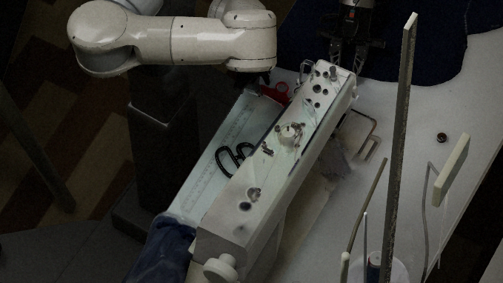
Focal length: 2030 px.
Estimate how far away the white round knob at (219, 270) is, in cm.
419.1
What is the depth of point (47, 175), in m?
4.854
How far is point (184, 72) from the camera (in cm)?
435.3
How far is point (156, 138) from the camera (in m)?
4.488
